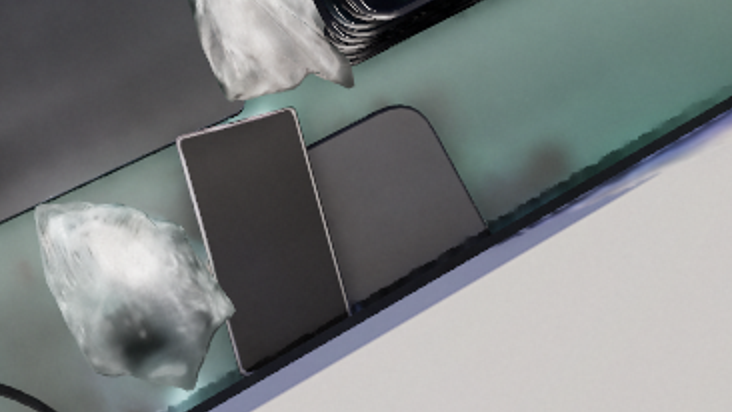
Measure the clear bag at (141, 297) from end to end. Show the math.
True span: about 13.0 cm
Edge pixels: (95, 204), (188, 391)
Span in the image = sqrt((188 - 95)^2 + (391 - 204)^2) = 209 px
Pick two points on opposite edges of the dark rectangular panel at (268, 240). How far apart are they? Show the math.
True span: about 8.1 cm
Edge pixels: (208, 257), (327, 224)
Span in the image = sqrt((327 - 208)^2 + (257 - 224)^2) = 123 px
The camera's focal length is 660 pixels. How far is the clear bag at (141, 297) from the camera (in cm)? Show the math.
Depth = focal length * true span / span in the image = 660 * 13.0 / 209 = 41.1 cm
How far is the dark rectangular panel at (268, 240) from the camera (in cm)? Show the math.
Depth = focal length * true span / span in the image = 660 * 8.1 / 123 = 43.5 cm
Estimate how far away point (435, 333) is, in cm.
31.0
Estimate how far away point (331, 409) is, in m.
0.291
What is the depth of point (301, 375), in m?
0.349
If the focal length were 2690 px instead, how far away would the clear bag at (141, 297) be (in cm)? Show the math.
Depth = focal length * true span / span in the image = 2690 * 13.0 / 209 = 167.3 cm
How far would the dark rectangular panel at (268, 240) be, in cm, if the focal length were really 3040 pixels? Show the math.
Depth = focal length * true span / span in the image = 3040 * 8.1 / 123 = 200.2 cm
